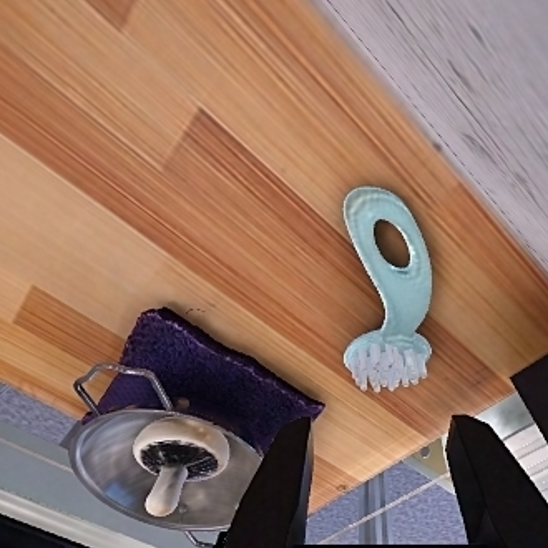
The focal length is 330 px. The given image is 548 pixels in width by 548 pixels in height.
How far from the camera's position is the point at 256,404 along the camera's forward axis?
180 millimetres

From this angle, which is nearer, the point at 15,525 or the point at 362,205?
the point at 362,205

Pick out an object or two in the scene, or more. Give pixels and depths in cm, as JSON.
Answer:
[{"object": "light blue brush", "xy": [381, 347], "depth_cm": 13.7}]

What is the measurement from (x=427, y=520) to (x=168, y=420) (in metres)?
1.367

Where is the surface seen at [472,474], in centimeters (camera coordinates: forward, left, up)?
(8.1, -6.1, -6.4)

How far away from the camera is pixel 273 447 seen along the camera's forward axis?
10.4 cm

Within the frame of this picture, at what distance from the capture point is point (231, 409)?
0.186 m

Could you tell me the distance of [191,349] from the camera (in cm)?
17.3

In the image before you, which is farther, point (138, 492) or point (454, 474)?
point (138, 492)

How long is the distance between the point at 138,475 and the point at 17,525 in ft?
0.587

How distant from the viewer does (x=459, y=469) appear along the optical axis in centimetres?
9.2

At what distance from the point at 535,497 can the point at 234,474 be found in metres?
0.168

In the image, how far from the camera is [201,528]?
0.189m

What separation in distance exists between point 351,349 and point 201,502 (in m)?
0.139

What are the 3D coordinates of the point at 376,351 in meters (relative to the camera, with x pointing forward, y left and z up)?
(0.133, -0.048, -0.040)

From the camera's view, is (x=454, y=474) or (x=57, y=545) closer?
(x=454, y=474)

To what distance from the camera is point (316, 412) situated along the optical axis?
0.575 feet

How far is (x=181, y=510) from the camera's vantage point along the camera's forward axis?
19.6 centimetres
